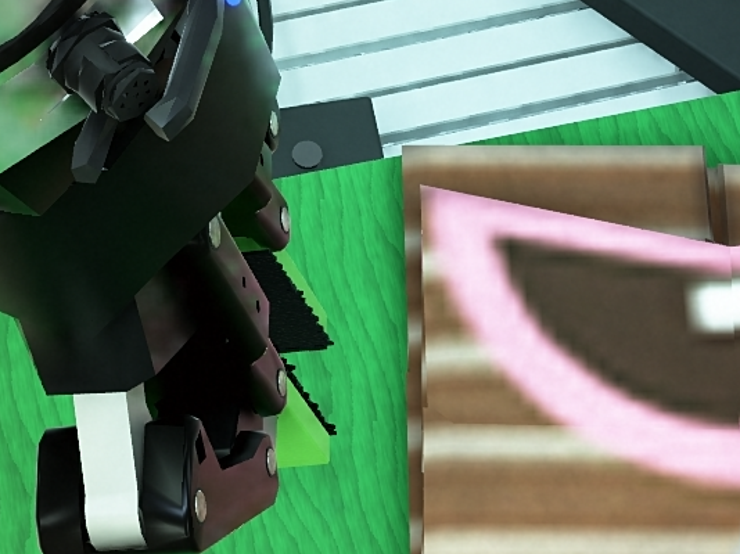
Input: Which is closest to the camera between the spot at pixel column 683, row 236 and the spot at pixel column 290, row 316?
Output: The spot at pixel column 290, row 316
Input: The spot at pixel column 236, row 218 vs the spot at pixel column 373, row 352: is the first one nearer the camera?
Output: Yes
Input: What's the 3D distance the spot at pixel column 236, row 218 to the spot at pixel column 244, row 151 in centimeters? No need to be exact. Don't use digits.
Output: Eight centimetres
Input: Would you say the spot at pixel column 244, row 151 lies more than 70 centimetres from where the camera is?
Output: No
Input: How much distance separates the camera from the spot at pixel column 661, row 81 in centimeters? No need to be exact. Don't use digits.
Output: Ninety-five centimetres
